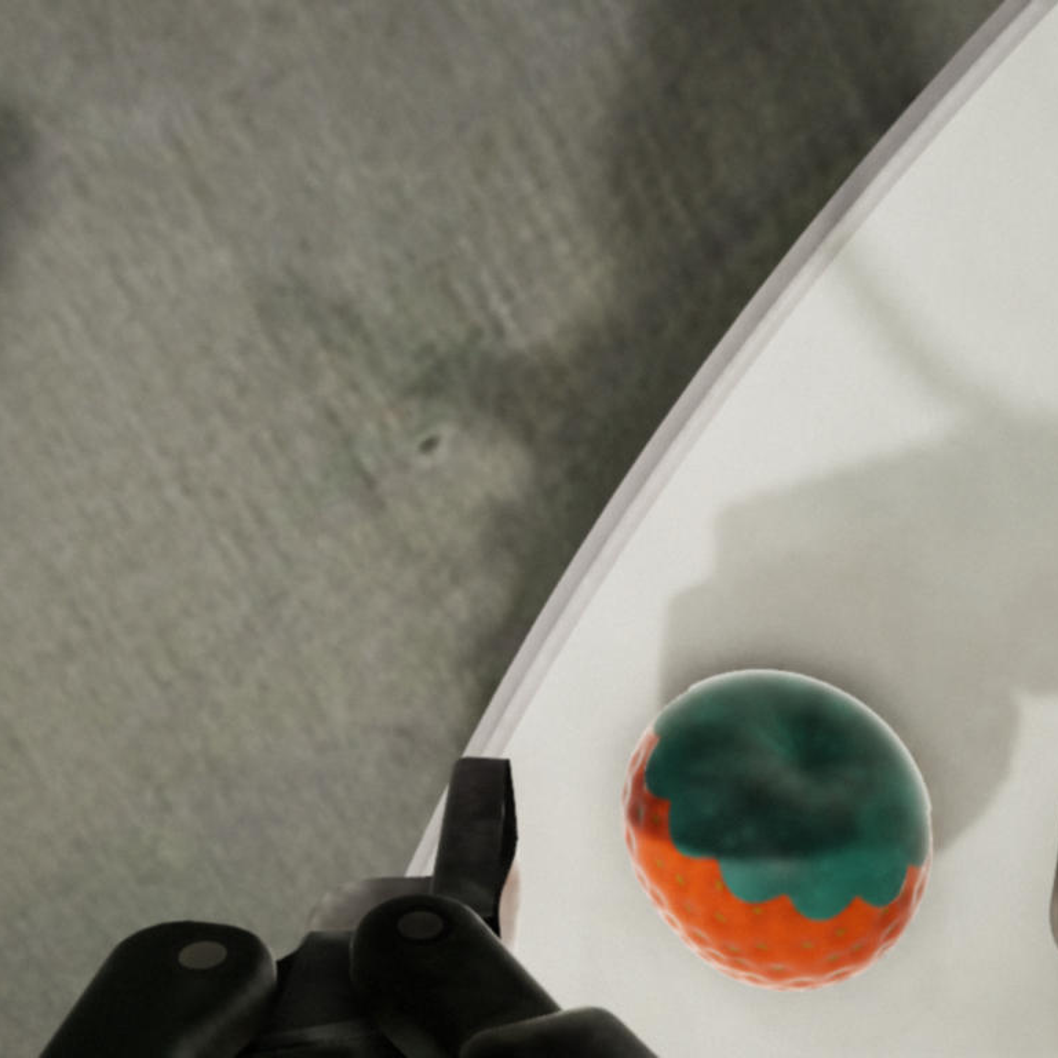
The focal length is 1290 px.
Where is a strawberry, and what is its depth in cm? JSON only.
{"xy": [796, 868], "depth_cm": 16.1}
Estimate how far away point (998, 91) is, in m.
0.179
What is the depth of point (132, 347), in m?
0.932
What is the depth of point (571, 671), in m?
0.200
